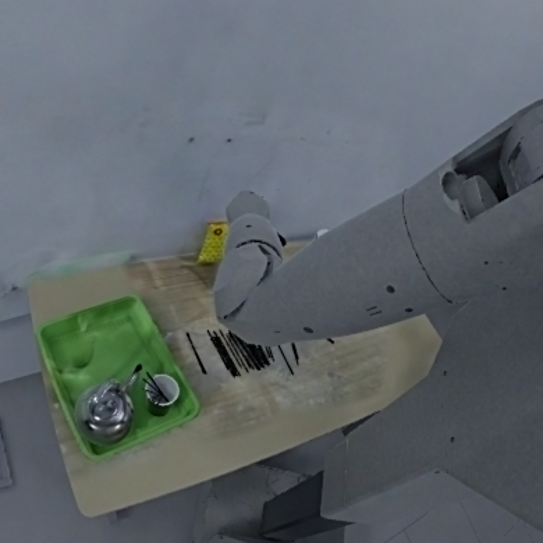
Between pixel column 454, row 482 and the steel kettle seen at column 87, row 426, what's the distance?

26.0 inches

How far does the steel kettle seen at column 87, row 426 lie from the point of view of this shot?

26.7 inches

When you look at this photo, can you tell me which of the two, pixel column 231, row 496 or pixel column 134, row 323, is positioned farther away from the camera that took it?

pixel column 231, row 496

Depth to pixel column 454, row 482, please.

20.2 inches

